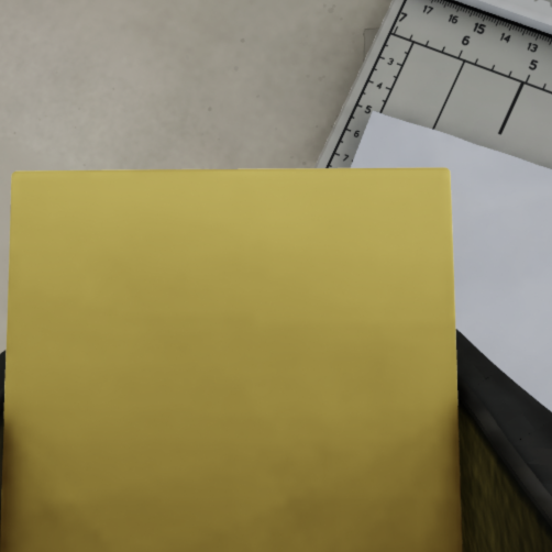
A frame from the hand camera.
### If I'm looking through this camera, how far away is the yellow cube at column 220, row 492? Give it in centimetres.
The depth is 8.0 centimetres.

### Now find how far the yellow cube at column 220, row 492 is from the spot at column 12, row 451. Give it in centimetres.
~2.8 centimetres

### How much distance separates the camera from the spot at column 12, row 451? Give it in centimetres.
Approximately 8.0 centimetres.

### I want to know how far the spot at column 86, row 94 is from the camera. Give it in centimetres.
It's about 27.8 centimetres away.

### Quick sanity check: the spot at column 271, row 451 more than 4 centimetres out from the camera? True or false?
true

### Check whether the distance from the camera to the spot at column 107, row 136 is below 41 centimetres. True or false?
true

